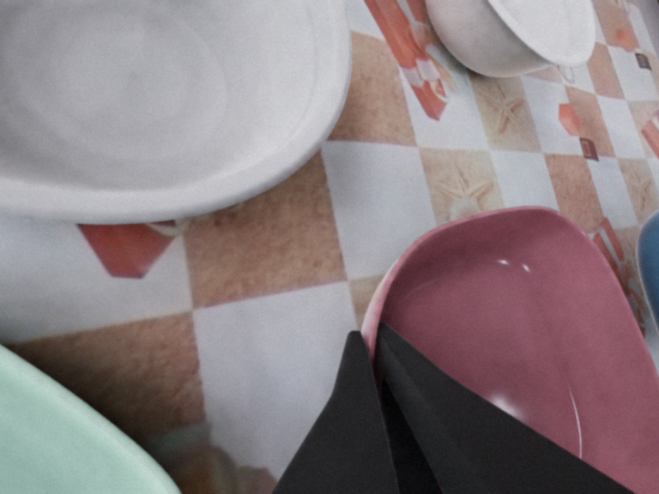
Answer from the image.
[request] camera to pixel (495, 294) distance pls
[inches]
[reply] 5.4in.
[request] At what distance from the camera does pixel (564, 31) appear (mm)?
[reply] 210mm.
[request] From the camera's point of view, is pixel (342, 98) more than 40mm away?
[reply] Yes.
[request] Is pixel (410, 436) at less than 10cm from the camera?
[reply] Yes.
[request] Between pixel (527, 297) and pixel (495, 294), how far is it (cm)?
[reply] 2.3cm.
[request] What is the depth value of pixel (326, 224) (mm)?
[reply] 134mm.
